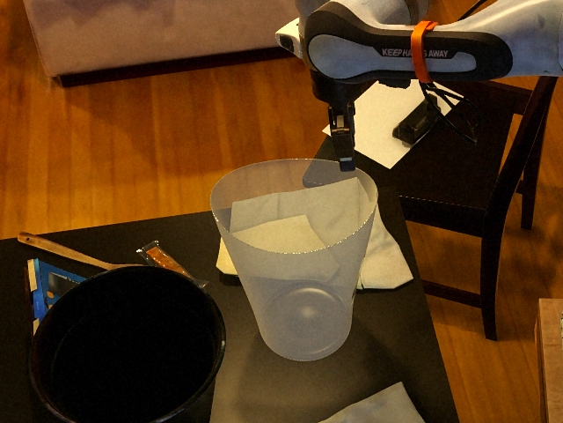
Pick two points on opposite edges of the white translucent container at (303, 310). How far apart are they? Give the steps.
Actual span: about 21.9 cm
Edge pixels: (223, 241), (360, 270)
Apparent span = sqrt((360 - 223)^2 + (270 - 241)^2) = 140 px
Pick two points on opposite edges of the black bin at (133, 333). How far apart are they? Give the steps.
Actual span: about 28.0 cm
Edge pixels: (31, 344), (226, 344)
Apparent span = 226 - 31 = 195 px
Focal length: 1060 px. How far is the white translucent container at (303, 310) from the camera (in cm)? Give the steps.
Depth = focal length * actual span / apparent span = 1060 * 21.9 / 140 = 165.8 cm
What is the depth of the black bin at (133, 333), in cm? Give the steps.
Depth = focal length * actual span / apparent span = 1060 * 28.0 / 195 = 152.2 cm
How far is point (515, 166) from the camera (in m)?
2.21
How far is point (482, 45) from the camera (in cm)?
114.9
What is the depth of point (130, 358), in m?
1.69
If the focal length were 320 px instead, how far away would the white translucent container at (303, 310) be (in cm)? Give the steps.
Depth = focal length * actual span / apparent span = 320 * 21.9 / 140 = 50.1 cm
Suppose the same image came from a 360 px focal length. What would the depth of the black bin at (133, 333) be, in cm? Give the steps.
Depth = focal length * actual span / apparent span = 360 * 28.0 / 195 = 51.7 cm
